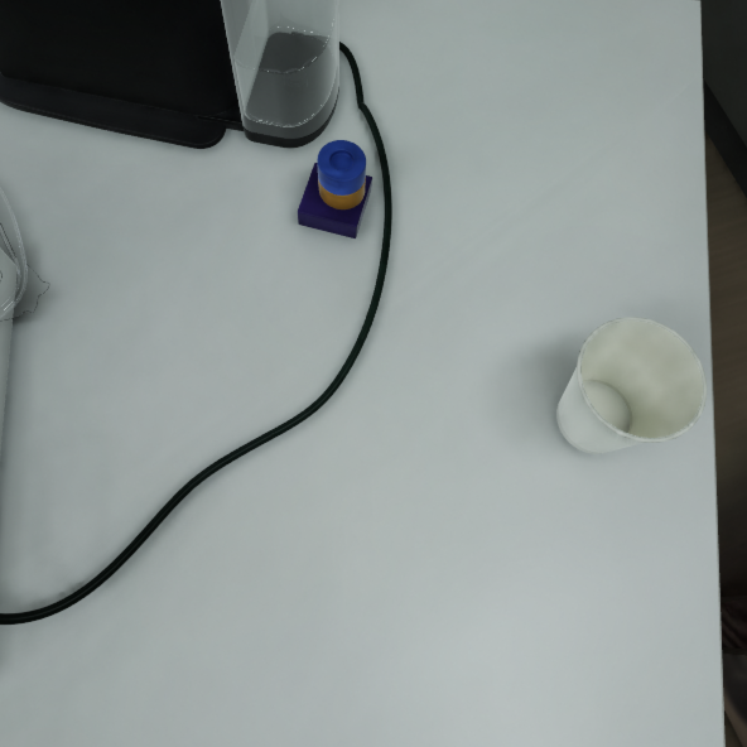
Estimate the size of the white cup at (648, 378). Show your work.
True size ≈ 10.0 cm
Opposite edges: (563, 394), (702, 368)
Size in the image = √((702 − 563)² + (394 − 368)²) = 141 px
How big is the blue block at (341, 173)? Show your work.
True size ≈ 4.5 cm
Opposite edges: (341, 140), (341, 195)
Size in the image = 195 − 140 = 55 px
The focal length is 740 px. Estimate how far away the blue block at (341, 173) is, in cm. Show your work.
Distance from the camera = focal length × true size / size in the image = 740 × 4.5 / 55 = 60.5 cm
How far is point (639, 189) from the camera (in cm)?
69.0
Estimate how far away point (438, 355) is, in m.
0.62
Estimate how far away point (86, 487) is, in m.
0.56
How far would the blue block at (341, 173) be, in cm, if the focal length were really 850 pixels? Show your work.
Distance from the camera = focal length × true size / size in the image = 850 × 4.5 / 55 = 69.5 cm
